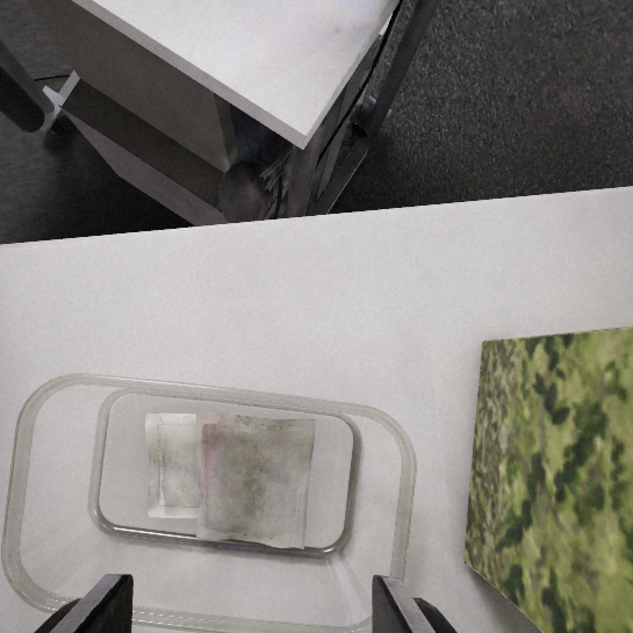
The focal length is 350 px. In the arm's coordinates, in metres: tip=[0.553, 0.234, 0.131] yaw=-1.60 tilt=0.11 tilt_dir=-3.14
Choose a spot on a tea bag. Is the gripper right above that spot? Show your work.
Tea bag: at (277, 466)
Where the gripper would land: (263, 483)
Error right in the picture ≈ 0.008 m
Error up in the picture ≈ 0.009 m
Picture right, in the arm's axes = (cos(yaw), sin(yaw)) = (cos(-1.60), sin(-1.60)) = (-0.029, -1.000)
Picture up, in the arm's axes = (-sin(yaw), cos(yaw)) = (1.000, -0.029)
Move = error right * picture right + error up * picture up = 0.008 * (-0.029, -1.000) + 0.009 * (1.000, -0.029) = (0.009, -0.008) m
Target = tip + move = (0.553, 0.234) + (0.009, -0.008) = (0.562, 0.226) m
Distance to move = sqrt(0.009^2 + (-0.008)^2) = 0.012 m
Lined up (within 0.02 m)? 0.012 < 0.02, so yes
